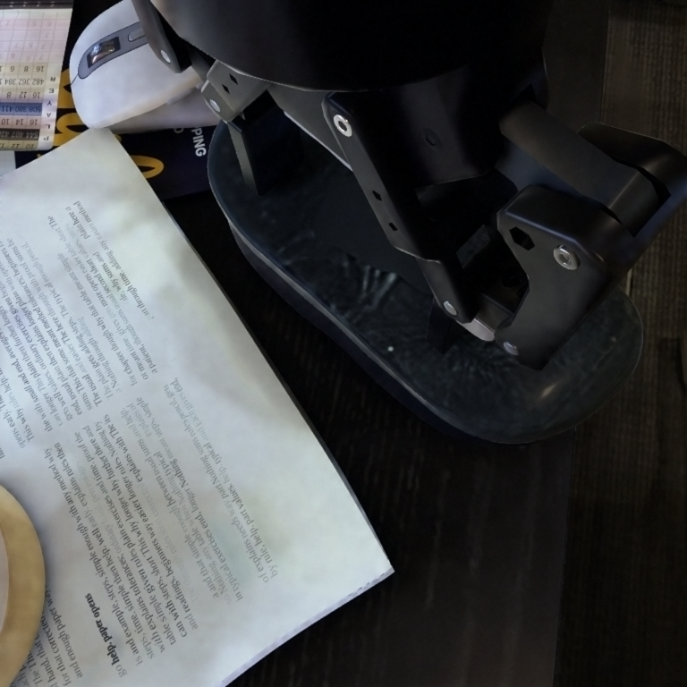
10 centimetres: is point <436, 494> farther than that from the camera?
yes
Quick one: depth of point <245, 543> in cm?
25.1 centimetres
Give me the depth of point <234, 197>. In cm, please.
24.8 centimetres
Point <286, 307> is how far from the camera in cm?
28.5 centimetres
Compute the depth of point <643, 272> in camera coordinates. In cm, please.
106.9 centimetres
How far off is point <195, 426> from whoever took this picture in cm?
26.7 centimetres
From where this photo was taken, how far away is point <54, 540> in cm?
25.6 centimetres
